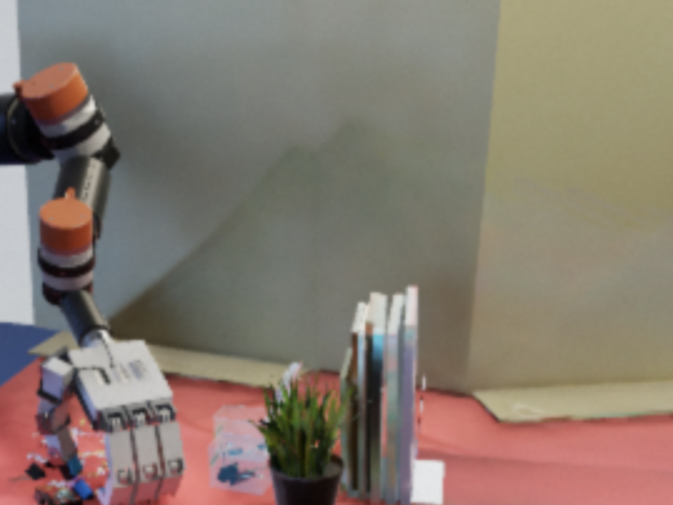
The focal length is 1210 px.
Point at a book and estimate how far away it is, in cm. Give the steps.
Pixel: (379, 391)
Endpoints: (375, 501), (379, 297)
Size in pixels = sqrt((379 - 375)**2 + (501 - 297)**2) = 204 px
Physical size ~ 26.2 cm
Depth = focal length * physical size / size in pixels = 1210 * 26.2 / 204 = 155.4 cm
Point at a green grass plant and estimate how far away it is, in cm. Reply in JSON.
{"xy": [308, 486], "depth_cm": 140.3}
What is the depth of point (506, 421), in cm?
173.9
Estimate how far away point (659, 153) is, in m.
1.792
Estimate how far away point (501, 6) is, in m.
1.649
